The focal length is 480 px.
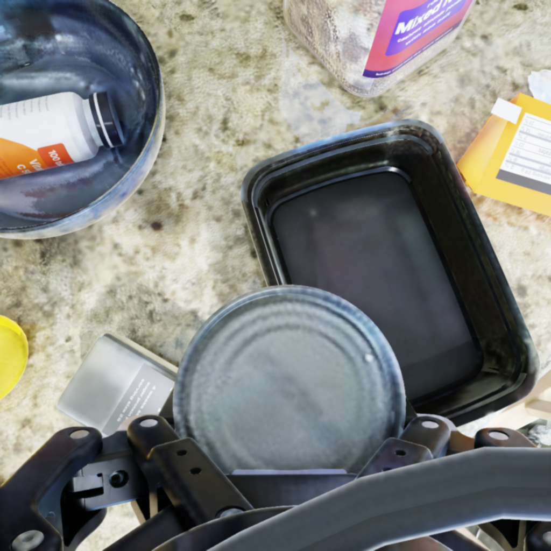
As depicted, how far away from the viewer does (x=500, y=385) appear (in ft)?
1.023

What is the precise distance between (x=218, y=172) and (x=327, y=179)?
0.086 meters

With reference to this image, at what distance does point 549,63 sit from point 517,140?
0.384 ft

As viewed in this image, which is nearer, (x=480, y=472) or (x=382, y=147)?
(x=480, y=472)

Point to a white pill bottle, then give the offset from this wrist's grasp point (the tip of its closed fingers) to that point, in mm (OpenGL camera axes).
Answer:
[44,137], offset (-161, 144, -125)

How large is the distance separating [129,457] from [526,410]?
1.863 ft

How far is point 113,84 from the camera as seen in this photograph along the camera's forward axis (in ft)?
1.241

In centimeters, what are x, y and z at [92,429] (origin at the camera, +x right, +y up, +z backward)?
(-5.4, -4.5, -14.1)

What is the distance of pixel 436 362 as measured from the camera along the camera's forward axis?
0.343 meters

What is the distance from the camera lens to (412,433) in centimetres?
13.7

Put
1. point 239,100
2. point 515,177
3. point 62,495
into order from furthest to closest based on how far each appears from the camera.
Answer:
point 239,100 → point 515,177 → point 62,495

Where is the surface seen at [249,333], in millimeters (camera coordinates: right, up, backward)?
(-9, -19, -160)

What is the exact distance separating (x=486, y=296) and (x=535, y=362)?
0.051m

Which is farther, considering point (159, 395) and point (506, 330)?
point (506, 330)

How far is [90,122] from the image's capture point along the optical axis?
1.093 ft

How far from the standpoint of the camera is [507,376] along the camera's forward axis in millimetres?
314

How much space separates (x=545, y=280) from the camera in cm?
36.2

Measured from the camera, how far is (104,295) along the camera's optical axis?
13.88 inches
